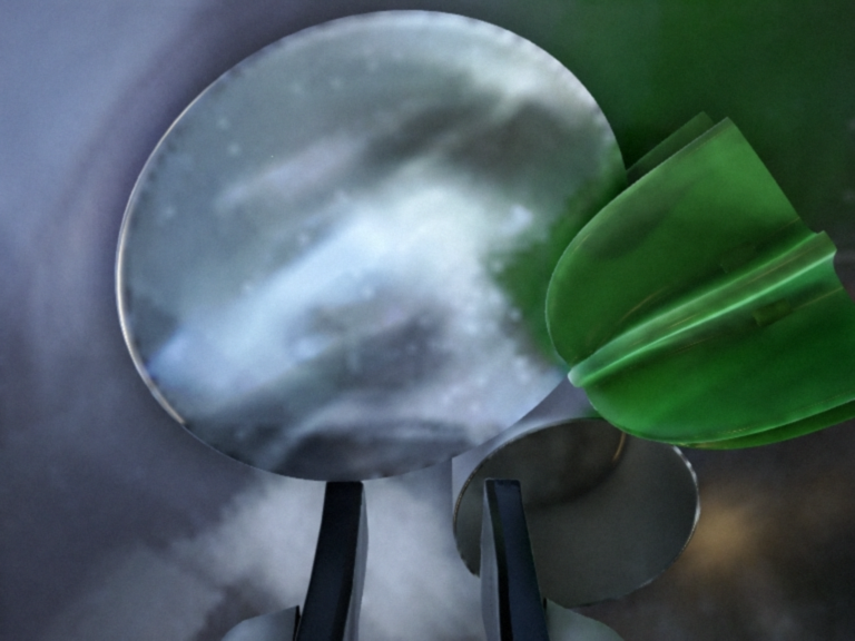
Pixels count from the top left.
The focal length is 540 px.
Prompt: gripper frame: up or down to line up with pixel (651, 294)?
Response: up

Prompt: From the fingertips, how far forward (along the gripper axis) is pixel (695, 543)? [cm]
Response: 1.9 cm

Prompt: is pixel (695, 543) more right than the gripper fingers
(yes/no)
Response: yes

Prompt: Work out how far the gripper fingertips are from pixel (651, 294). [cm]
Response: 6.2 cm

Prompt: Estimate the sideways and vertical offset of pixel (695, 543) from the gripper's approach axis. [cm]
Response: right 7.3 cm, down 3.5 cm

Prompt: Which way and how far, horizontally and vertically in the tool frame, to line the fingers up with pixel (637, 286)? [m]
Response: right 0.036 m, up 0.049 m

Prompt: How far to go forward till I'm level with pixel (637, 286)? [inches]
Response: 0.2 in

